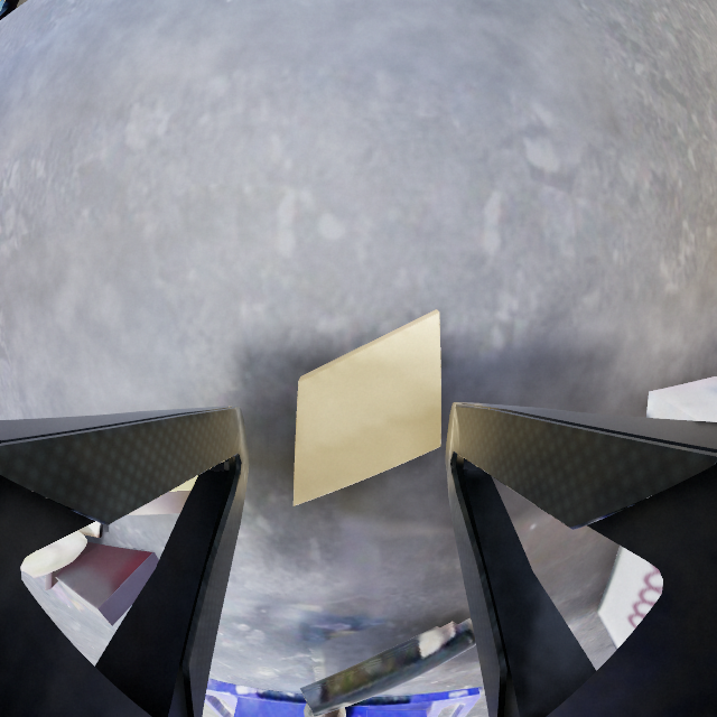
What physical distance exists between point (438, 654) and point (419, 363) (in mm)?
102

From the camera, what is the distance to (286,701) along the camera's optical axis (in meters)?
0.125

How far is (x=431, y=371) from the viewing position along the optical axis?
2.89 inches

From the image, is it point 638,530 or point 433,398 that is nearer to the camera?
point 638,530

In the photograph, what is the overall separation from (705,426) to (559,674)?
0.134 ft

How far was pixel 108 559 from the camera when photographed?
0.091 metres

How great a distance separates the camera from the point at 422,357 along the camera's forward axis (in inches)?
2.86

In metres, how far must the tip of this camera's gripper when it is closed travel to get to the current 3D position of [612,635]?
0.150

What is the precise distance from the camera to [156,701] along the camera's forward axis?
2.8 cm

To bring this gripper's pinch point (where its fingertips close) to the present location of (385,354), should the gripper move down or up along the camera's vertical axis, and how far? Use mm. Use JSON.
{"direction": "up", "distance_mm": 18}

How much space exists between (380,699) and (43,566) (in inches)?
6.69

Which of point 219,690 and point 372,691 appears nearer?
point 372,691

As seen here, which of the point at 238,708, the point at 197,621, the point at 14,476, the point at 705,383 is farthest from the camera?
the point at 238,708

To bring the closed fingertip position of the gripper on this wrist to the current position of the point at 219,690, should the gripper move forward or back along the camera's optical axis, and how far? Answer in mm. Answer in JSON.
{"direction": "forward", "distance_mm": 52}

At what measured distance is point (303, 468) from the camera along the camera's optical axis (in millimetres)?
81

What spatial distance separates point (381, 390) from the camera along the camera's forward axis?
0.245ft

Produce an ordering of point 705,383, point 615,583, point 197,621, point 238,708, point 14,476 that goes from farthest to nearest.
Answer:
point 238,708, point 615,583, point 705,383, point 197,621, point 14,476

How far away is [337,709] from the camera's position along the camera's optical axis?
7.7 centimetres

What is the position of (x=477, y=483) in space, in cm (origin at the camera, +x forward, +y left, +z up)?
(6.1, -2.2, -2.3)

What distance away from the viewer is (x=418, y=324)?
7.1cm

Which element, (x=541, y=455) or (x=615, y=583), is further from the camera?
(x=615, y=583)

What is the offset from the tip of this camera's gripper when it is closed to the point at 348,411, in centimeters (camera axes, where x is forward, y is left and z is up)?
(0.4, 0.0, 0.6)

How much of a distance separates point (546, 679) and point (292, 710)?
175 mm

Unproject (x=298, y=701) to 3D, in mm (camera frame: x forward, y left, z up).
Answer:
(126, 31, -179)

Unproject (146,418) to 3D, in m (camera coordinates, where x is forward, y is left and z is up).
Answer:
(0.038, 0.026, -0.007)

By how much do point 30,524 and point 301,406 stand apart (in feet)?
0.196
